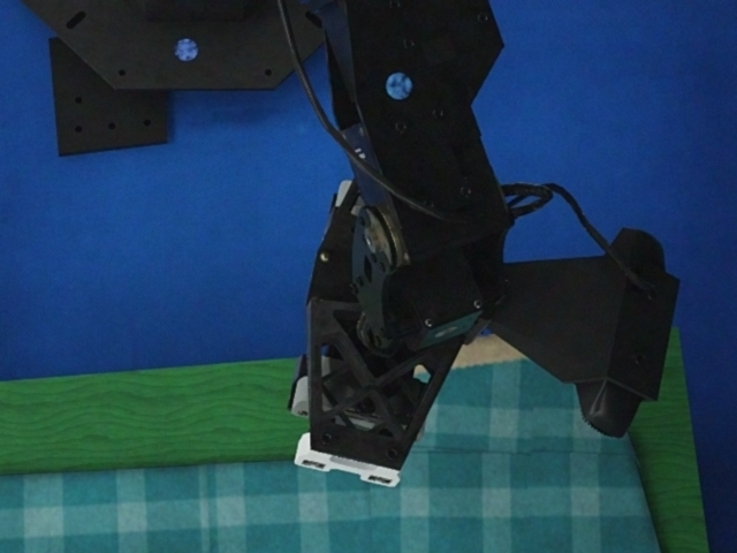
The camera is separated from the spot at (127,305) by 4.5 ft.
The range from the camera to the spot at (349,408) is 3.7 ft.
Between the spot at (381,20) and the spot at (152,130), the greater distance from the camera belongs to the spot at (152,130).
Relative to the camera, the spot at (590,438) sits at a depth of 4.1 ft.
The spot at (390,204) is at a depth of 3.3 ft.
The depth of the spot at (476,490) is 4.1 ft.
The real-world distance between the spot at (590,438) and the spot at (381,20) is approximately 1.1 ft.
